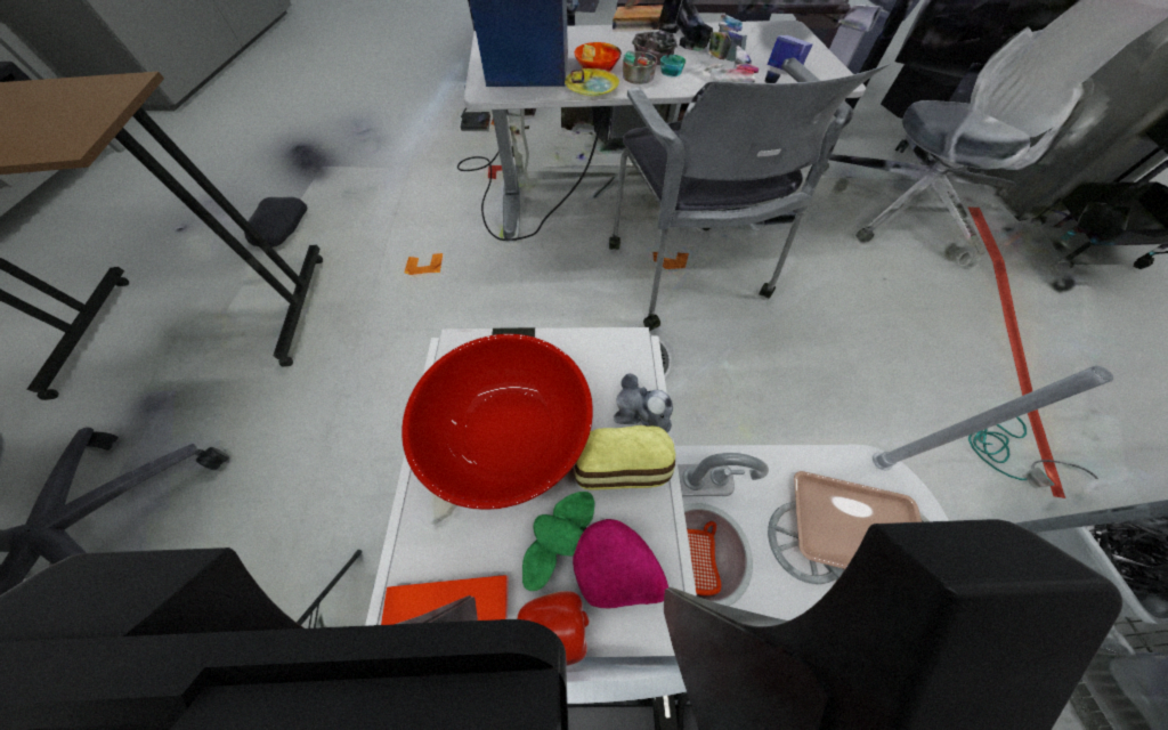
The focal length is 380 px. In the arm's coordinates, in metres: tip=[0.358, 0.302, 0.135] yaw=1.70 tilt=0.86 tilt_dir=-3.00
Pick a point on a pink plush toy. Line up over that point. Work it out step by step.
Pink plush toy: pixel (609, 544)
Going straight down, the gripper lands at: (577, 595)
Offset right in the image ≈ 0.025 m
Offset up in the image ≈ 0.031 m
Image right, in the arm's axes = (cos(yaw), sin(yaw)) = (cos(1.70), sin(1.70)) = (-0.129, 0.992)
Image up, in the arm's axes = (-sin(yaw), cos(yaw)) = (-0.992, -0.129)
Move = offset right * image right + offset up * image up = 0.025 * (-0.129, 0.992) + 0.031 * (-0.992, -0.129) = (-0.034, 0.021) m
Target = tip + move = (0.358, 0.302) + (-0.034, 0.021) = (0.324, 0.323) m
Length of the move = sqrt((-0.034)^2 + 0.021^2) = 0.040 m
Already lined up (within 0.02 m)? 0.040 >= 0.02, so no
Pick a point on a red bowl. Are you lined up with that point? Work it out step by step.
Red bowl: pixel (516, 427)
Going straight down, the gripper lands at: (577, 595)
Offset right in the image ≈ -0.055 m
Offset up in the image ≈ 0.140 m
Image right, in the arm's axes = (cos(yaw), sin(yaw)) = (cos(1.70), sin(1.70)) = (-0.129, 0.992)
Image up, in the arm's axes = (-sin(yaw), cos(yaw)) = (-0.992, -0.129)
Move = offset right * image right + offset up * image up = -0.055 * (-0.129, 0.992) + 0.140 * (-0.992, -0.129) = (-0.132, -0.073) m
Target = tip + move = (0.358, 0.302) + (-0.132, -0.073) = (0.226, 0.229) m
Length of the move = sqrt((-0.132)^2 + (-0.073)^2) = 0.151 m
Lined up (within 0.02 m)? 0.151 >= 0.02, so no
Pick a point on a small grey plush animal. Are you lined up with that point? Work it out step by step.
Small grey plush animal: pixel (651, 404)
Going straight down, the gripper lands at: (577, 595)
Offset right in the image ≈ 0.071 m
Offset up in the image ≈ 0.143 m
Image right, in the arm's axes = (cos(yaw), sin(yaw)) = (cos(1.70), sin(1.70)) = (-0.129, 0.992)
Image up, in the arm's axes = (-sin(yaw), cos(yaw)) = (-0.992, -0.129)
Move = offset right * image right + offset up * image up = 0.071 * (-0.129, 0.992) + 0.143 * (-0.992, -0.129) = (-0.151, 0.052) m
Target = tip + move = (0.358, 0.302) + (-0.151, 0.052) = (0.207, 0.354) m
Length of the move = sqrt((-0.151)^2 + 0.052^2) = 0.160 m
Lined up (within 0.02 m)? 0.160 >= 0.02, so no
